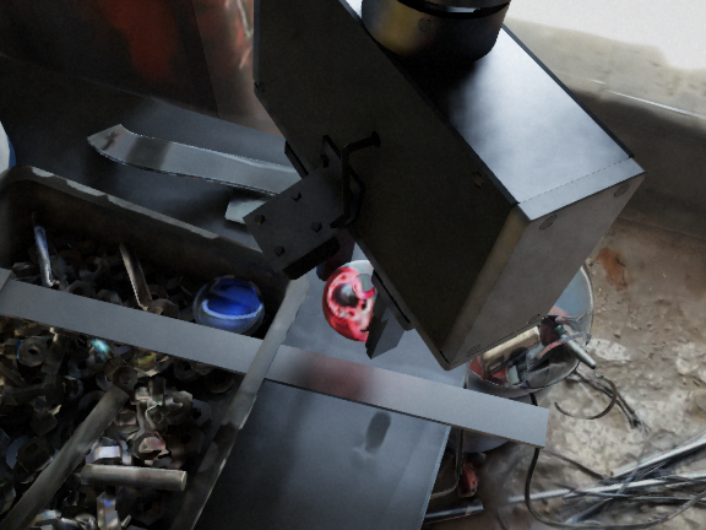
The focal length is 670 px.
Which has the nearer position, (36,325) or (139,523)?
(139,523)

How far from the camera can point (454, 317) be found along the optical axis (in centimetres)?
20.7

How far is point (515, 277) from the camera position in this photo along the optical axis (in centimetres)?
18.6

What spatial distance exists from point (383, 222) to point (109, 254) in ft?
0.873

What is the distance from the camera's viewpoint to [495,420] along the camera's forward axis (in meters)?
0.337

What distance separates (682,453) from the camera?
3.979ft

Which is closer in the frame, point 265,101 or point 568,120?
point 568,120

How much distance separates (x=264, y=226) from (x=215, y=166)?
218mm

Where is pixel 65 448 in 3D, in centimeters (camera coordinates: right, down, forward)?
(-14.6, 9.3, 34.6)

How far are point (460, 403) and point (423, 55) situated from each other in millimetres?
205

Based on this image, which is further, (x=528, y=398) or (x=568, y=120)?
(x=528, y=398)

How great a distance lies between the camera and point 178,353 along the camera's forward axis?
1.167ft

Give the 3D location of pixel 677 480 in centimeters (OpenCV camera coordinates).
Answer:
(58.6, 38.8, 119.1)

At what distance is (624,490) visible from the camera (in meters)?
1.179

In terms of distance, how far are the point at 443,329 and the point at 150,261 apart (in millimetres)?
259

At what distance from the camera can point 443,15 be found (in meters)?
0.177

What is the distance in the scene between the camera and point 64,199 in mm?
413
